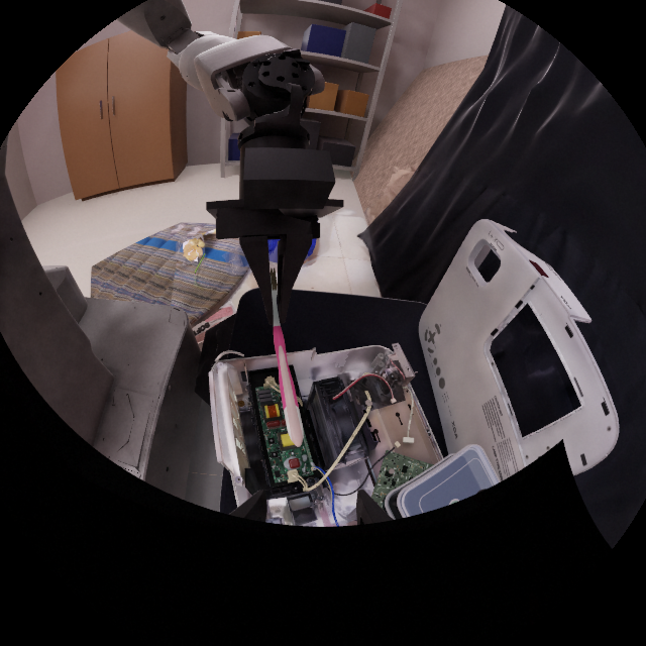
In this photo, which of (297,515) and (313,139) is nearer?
(297,515)

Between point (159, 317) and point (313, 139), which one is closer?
point (159, 317)

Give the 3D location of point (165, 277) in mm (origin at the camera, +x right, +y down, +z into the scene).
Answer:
(-582, -169, 799)

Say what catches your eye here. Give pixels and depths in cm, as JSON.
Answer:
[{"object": "pink toothbrush", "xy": [292, 400], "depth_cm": 17.5}, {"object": "white projector top cover", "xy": [473, 415], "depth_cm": 26.7}]

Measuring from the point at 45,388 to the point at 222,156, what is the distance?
5.726 feet

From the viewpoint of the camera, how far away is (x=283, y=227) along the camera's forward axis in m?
0.173

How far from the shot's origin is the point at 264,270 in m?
0.181

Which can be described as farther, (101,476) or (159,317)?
(159,317)

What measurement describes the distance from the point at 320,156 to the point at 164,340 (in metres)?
0.409

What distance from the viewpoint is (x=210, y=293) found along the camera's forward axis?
0.777 meters

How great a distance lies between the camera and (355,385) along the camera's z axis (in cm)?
28.4

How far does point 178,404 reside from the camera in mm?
379

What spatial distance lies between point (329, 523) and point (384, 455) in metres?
0.116

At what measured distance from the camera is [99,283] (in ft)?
2.357

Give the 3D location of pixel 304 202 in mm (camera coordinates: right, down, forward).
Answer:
(-10, -62, 119)

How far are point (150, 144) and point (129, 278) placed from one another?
1115 mm

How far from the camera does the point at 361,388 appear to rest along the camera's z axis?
0.287 metres

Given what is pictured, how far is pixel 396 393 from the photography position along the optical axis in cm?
30.0
